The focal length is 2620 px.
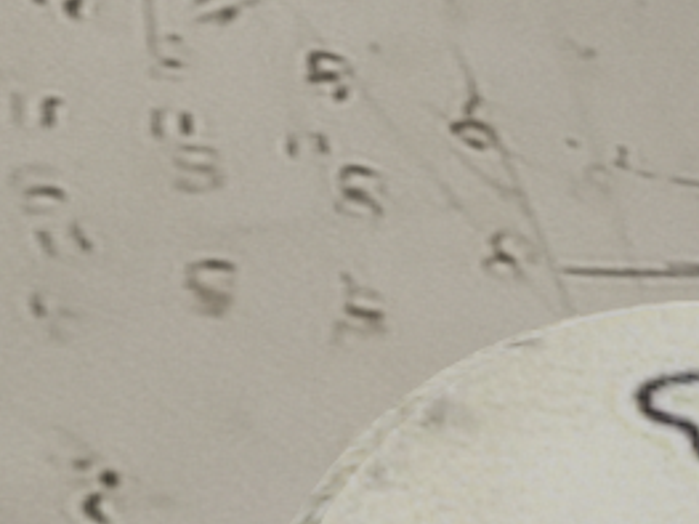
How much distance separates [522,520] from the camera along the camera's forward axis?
0.14m

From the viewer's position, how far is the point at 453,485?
0.467 feet

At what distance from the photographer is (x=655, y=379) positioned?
0.490 ft

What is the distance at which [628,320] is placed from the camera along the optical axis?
151 mm

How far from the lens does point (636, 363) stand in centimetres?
15.0
